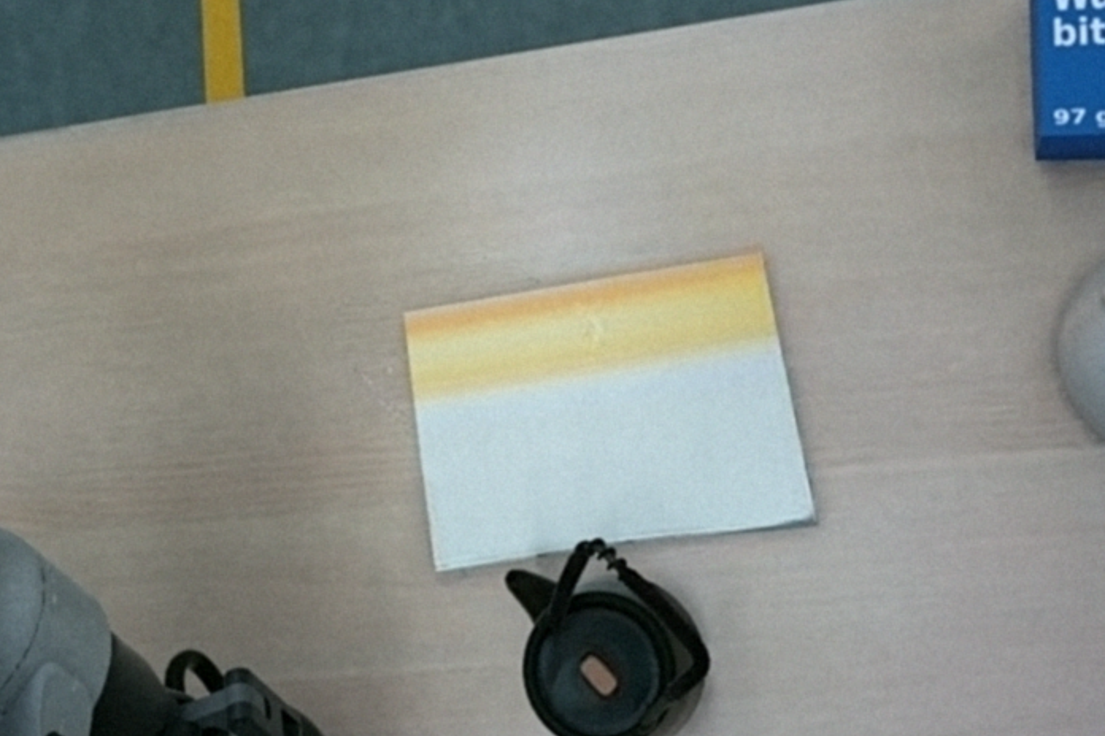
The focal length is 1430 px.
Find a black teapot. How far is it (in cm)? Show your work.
Location: (554, 606)
Endpoints: (524, 683), (690, 615)
Size in pixels = sqrt((690 - 524)^2 + (683 - 615)^2) = 179 px
Physical size ≈ 9.5 cm
Depth = focal length * physical size / size in pixels = 1430 * 9.5 / 179 = 75.9 cm
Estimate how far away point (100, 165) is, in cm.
91.5
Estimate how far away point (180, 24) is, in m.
1.99
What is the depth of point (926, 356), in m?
0.76
